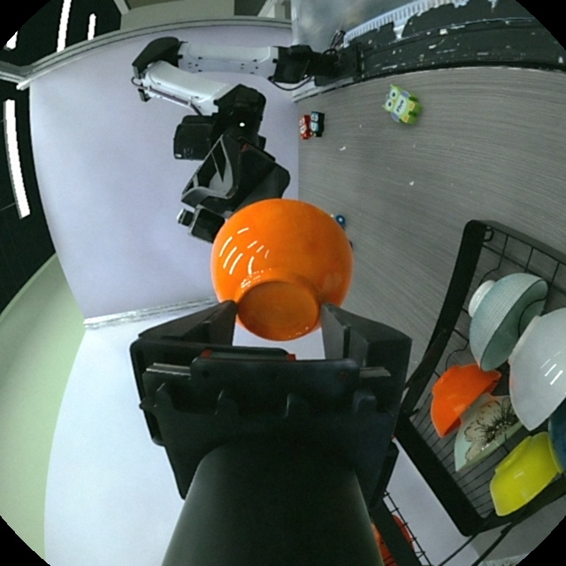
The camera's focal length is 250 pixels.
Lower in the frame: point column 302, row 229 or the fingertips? In the frame, the fingertips appear lower than point column 302, row 229.
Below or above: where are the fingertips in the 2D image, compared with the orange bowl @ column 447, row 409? The fingertips appear above the orange bowl @ column 447, row 409 in the 2D image.
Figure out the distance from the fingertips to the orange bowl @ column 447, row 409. The orange bowl @ column 447, row 409 sits 228 millimetres from the gripper's fingertips.
